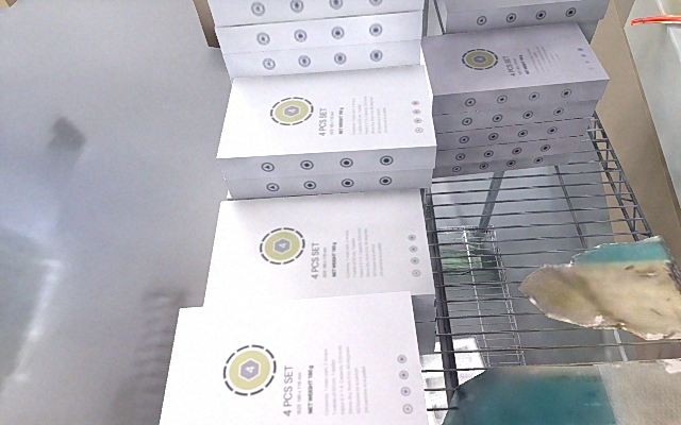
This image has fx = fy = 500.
**Question:** Along the viewing direction, how far away is pixel (645, 56)? Don't use digits.
**Answer:** eight hundred ninety-six millimetres

**Question:** Is pixel (249, 351) nearer to the camera than the wire rack located at (450, 375), or the other way round?
**Answer:** pixel (249, 351)

**Question:** I want the one farther from the camera, pixel (428, 202) or the white printed box located at (241, 187).
**Answer:** pixel (428, 202)

**Question:** Work out how far pixel (249, 351) is from the white printed box located at (241, 187). Don't use digits.
**Answer:** one hundred fifty-seven millimetres

